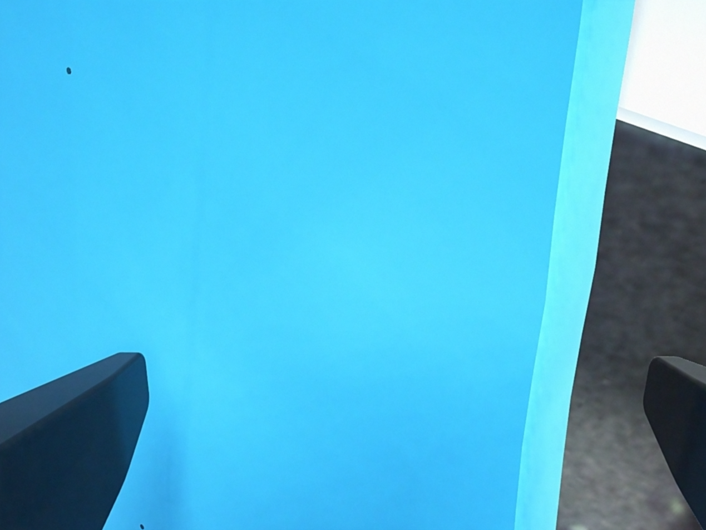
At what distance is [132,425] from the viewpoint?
0.10 metres

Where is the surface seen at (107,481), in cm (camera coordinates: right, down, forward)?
(-3.6, 3.2, 9.4)

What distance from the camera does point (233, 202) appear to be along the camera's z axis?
0.352 feet

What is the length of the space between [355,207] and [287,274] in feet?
0.06

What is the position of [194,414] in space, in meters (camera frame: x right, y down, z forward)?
(-0.033, 0.031, 0.132)

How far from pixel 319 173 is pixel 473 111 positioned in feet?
0.09

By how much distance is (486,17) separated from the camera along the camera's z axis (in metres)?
0.07

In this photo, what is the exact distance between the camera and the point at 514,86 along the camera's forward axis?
0.238 feet

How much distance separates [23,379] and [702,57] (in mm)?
182

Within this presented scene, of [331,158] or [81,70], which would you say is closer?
[331,158]

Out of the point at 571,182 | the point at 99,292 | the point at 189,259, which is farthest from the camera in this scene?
the point at 99,292

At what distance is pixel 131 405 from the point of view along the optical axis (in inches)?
4.04

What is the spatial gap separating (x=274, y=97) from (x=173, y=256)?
1.65 inches

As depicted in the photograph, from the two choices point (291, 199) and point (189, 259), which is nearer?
point (291, 199)

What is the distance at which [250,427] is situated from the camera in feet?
0.40

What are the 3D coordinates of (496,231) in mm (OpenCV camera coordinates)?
(18, -4, 79)

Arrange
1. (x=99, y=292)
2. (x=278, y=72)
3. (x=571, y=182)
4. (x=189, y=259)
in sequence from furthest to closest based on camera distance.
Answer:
(x=99, y=292) → (x=189, y=259) → (x=278, y=72) → (x=571, y=182)

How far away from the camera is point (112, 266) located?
136 mm

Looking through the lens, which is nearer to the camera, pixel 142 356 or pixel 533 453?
pixel 533 453

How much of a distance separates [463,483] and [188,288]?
0.204 feet

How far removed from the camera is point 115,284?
0.14m

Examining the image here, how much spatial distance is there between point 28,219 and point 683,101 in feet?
0.47

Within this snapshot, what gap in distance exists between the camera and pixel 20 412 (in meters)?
0.08
